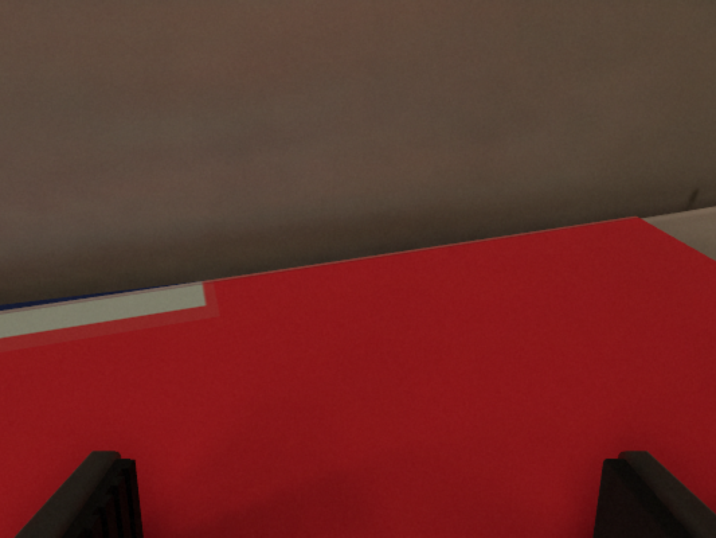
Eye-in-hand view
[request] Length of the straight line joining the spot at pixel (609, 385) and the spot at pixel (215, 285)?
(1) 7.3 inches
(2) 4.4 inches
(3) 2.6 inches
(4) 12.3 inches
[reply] 2
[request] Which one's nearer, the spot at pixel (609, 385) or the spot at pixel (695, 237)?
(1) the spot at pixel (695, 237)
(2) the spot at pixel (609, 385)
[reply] 2
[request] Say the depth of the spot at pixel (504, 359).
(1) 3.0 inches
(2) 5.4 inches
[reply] 2
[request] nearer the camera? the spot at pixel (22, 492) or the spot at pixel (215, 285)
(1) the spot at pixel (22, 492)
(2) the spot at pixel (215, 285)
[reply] 1
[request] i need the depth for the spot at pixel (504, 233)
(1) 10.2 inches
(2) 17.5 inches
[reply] 1
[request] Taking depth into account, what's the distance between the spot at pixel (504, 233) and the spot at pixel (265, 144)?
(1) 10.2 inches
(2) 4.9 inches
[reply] 2
